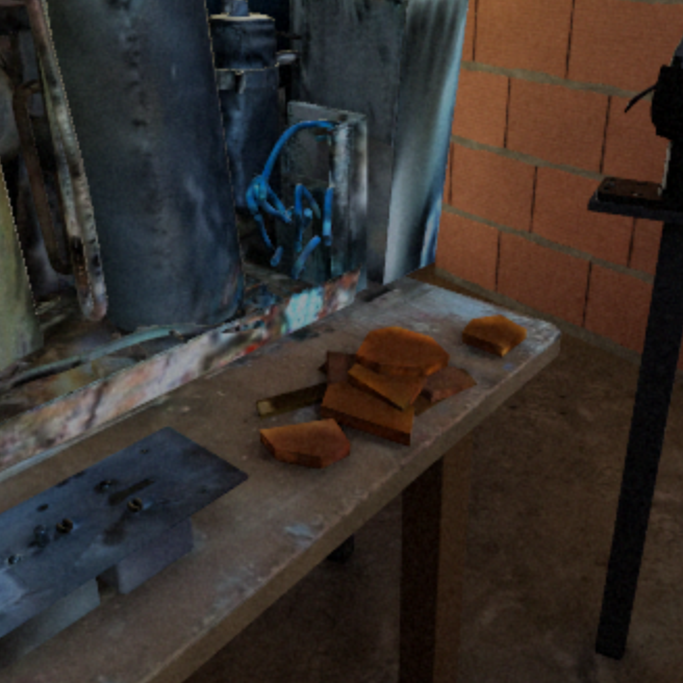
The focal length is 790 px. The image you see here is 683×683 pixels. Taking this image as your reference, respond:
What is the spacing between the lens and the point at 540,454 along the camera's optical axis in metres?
1.614

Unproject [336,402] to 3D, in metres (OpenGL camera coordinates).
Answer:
(-0.003, -0.039, -0.522)

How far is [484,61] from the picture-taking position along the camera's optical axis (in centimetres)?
197.7

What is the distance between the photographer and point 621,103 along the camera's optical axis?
171.0 cm

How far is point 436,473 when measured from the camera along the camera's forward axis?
2.208 feet

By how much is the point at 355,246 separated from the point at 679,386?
1420 mm

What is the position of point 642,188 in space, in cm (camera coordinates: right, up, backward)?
(35.1, 17.8, -88.7)

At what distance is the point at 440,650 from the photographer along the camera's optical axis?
775 mm

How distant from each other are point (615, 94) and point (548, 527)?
0.970m

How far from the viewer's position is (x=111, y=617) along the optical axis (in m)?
0.393

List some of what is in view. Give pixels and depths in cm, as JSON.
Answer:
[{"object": "weathered grey box", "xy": [415, 15], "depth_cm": 55.6}, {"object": "metal bracket plate", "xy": [103, 509], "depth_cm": 40.2}, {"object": "open air conditioner chassis", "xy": [111, 357], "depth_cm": 56.5}, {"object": "blue cable", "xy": [253, 196], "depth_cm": 56.2}, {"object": "orange polygonal block", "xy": [479, 336], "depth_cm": 60.0}, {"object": "brown strip", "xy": [309, 396], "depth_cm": 54.8}]

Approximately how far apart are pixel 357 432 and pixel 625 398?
142.2 centimetres

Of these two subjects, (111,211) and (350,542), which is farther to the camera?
(350,542)

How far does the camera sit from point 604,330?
1957 millimetres

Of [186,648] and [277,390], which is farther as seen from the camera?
[277,390]

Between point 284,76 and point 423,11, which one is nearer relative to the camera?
point 423,11

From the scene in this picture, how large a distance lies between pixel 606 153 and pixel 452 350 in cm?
136.6

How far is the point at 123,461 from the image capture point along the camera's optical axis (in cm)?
43.5
